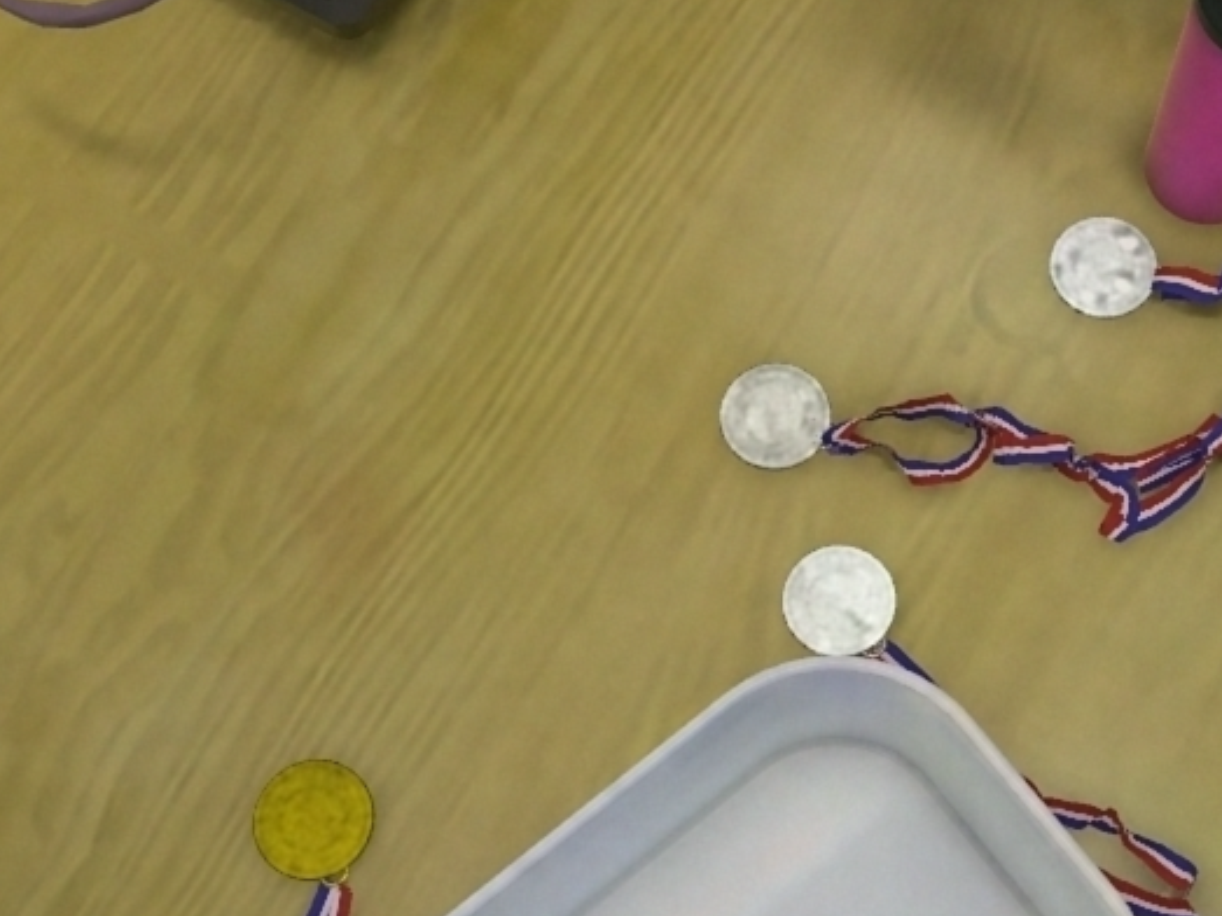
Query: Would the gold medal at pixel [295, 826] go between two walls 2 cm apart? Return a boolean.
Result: false
